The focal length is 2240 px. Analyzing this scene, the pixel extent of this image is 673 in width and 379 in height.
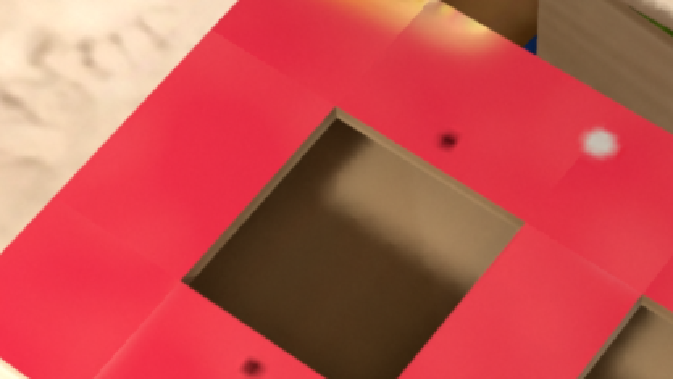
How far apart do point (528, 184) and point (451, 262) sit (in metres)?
0.037

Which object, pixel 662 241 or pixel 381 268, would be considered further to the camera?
pixel 381 268

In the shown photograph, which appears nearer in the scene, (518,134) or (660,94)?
(518,134)

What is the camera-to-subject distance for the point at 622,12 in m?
0.365

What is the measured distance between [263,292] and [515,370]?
58 mm

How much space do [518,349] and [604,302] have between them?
0.52 inches

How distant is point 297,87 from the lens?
0.313m

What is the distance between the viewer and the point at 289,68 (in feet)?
1.032

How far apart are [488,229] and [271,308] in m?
0.035

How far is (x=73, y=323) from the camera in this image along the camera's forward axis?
296 millimetres

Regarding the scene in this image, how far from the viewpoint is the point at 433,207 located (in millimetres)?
341

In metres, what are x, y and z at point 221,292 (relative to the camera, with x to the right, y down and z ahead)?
(-0.017, 0.015, 0.336)

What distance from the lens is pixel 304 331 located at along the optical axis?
0.332 m

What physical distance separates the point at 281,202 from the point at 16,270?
0.056 meters

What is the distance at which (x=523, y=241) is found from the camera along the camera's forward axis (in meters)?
0.298

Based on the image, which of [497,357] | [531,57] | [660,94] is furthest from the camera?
[660,94]

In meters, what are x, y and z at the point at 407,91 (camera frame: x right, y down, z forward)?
(0.010, -0.014, 0.312)

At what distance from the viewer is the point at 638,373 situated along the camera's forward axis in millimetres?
325

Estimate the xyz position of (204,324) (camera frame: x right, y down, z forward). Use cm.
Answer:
(-1.7, 1.8, 29.4)

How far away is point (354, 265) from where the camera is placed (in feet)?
1.106

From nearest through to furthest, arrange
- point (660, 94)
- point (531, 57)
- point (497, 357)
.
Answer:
point (497, 357) < point (531, 57) < point (660, 94)
